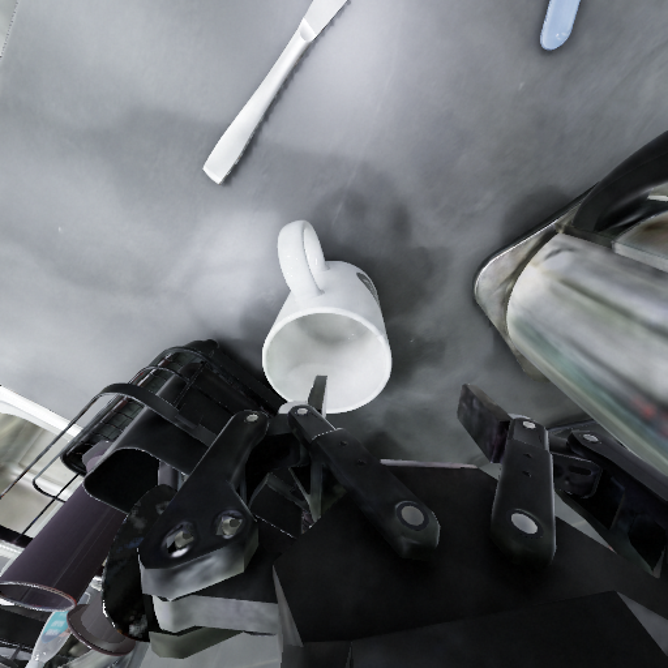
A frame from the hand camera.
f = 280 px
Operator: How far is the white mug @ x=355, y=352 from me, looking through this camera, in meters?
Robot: Approximately 0.260m
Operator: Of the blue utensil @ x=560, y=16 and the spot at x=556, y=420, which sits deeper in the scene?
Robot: The spot at x=556, y=420
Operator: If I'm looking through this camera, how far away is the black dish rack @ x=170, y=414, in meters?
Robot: Approximately 0.191m
